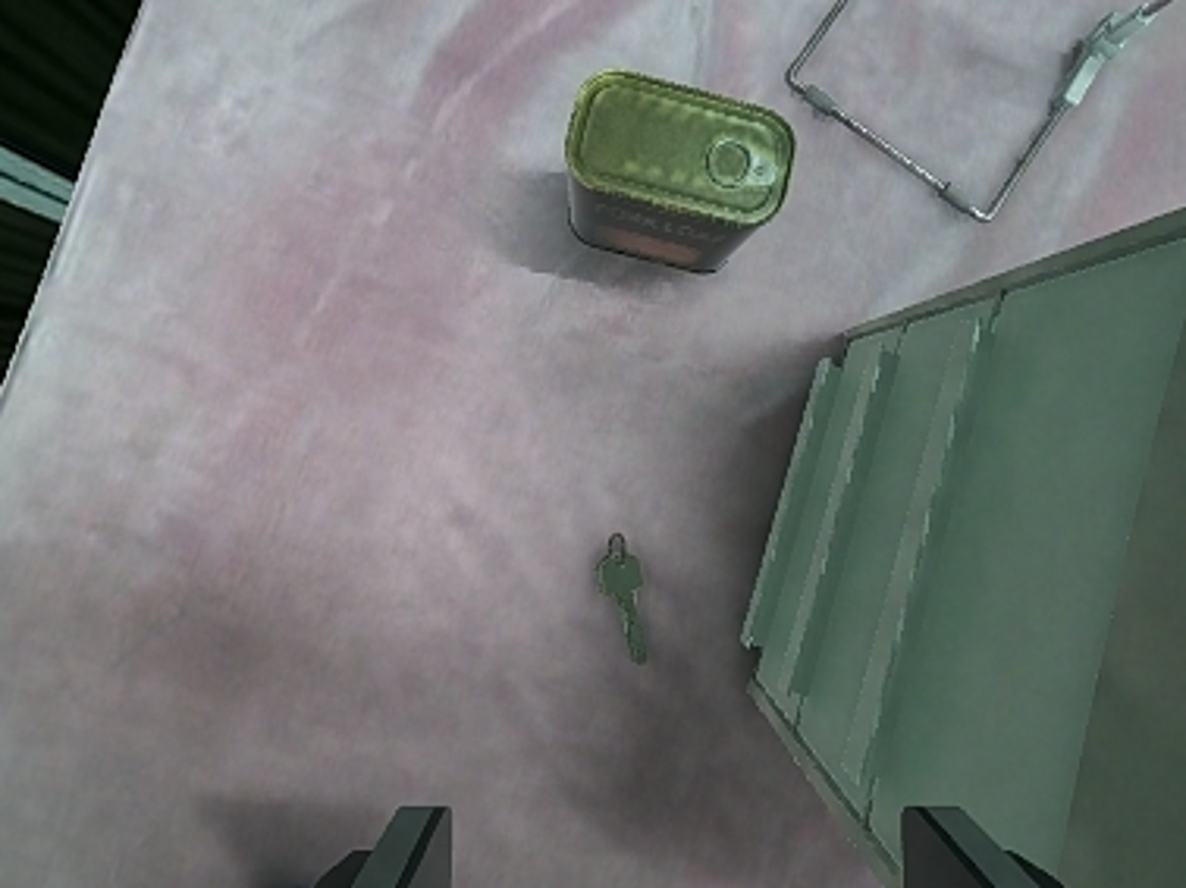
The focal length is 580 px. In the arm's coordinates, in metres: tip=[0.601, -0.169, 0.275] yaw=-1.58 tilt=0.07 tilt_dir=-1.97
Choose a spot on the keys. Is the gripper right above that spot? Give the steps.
Keys: pixel (622, 572)
Where the gripper would land: (597, 546)
Offset right in the image: about 0.013 m
Offset up in the image: about -0.012 m
Image right, in the arm's axes = (cos(yaw), sin(yaw)) = (cos(-1.58), sin(-1.58)) = (-0.009, -1.000)
Image up, in the arm's axes = (-sin(yaw), cos(yaw)) = (1.000, -0.009)
Move = offset right * image right + offset up * image up = 0.013 * (-0.009, -1.000) + (-0.012) * (1.000, -0.009) = (-0.012, -0.013) m
New position = tip + move = (0.601, -0.169) + (-0.012, -0.013) = (0.589, -0.182) m
Length of the move = sqrt((-0.012)^2 + (-0.013)^2) = 0.018 m
Lined up (within 0.02 m)? 0.018 < 0.02, so yes
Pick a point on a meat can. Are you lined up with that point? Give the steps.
Meat can: pixel (641, 167)
Where the gripper would land: (597, 546)
Offset right in the image: about 0.014 m
Offset up in the image: about 0.174 m
Image right, in the arm's axes = (cos(yaw), sin(yaw)) = (cos(-1.58), sin(-1.58)) = (-0.009, -1.000)
Image up, in the arm's axes = (-sin(yaw), cos(yaw)) = (1.000, -0.009)
Move = offset right * image right + offset up * image up = 0.014 * (-0.009, -1.000) + 0.174 * (1.000, -0.009) = (0.174, -0.016) m
New position = tip + move = (0.601, -0.169) + (0.174, -0.016) = (0.775, -0.185) m
Length of the move = sqrt(0.174^2 + (-0.016)^2) = 0.175 m
Lined up (within 0.02 m)? 0.175 >= 0.02, so no
